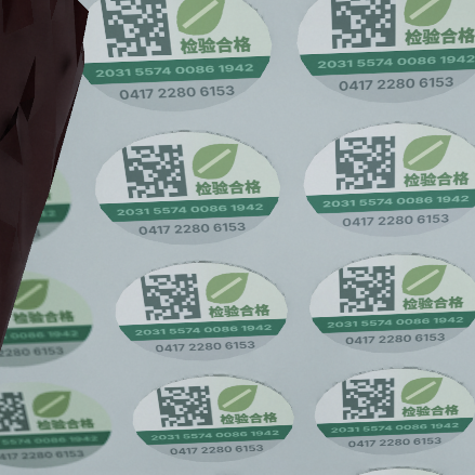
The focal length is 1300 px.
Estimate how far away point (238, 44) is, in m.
0.153
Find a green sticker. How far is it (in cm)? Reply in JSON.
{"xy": [401, 427], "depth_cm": 19.1}
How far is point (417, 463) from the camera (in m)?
0.196
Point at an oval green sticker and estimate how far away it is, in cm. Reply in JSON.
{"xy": [188, 61], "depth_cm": 15.4}
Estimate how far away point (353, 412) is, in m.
0.189
